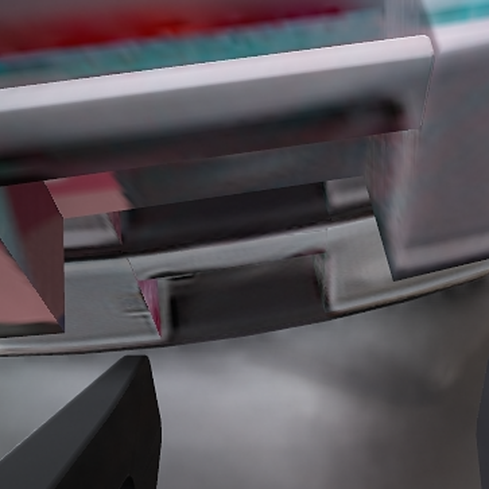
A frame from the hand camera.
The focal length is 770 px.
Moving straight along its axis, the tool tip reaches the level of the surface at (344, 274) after 9.9 centimeters.
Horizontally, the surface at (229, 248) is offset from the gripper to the left.
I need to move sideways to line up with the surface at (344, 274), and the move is 0.6 centimeters right.
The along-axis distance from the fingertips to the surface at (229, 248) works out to 8.5 centimeters.
